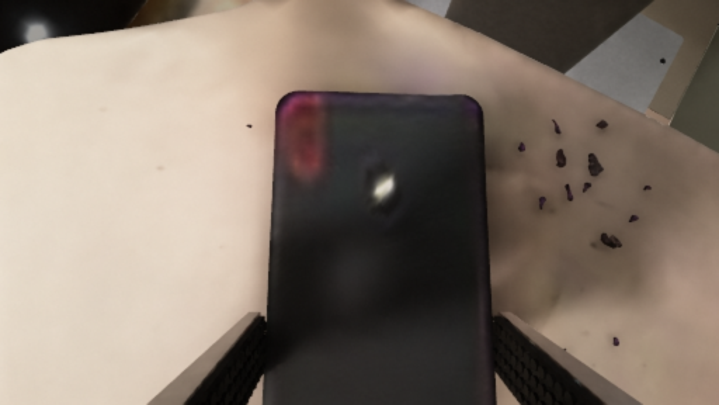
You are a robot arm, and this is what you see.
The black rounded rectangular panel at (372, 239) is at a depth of 12 centimetres.
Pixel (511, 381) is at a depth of 11 centimetres.
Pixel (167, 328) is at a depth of 14 centimetres.
